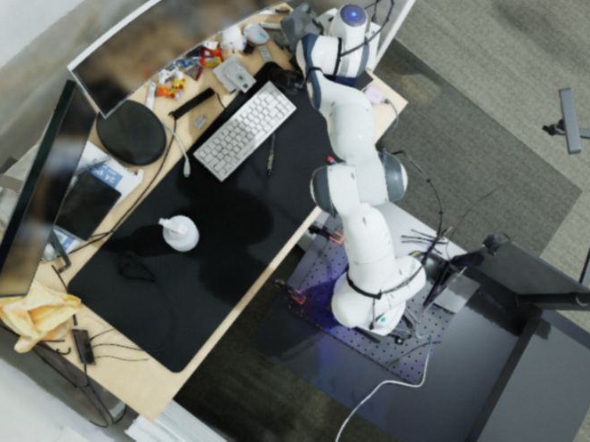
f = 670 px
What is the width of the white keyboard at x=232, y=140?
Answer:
about 0.4 ft
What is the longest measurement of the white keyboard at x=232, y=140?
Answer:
about 1.0 ft
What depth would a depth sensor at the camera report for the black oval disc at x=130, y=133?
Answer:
about 6.3 ft
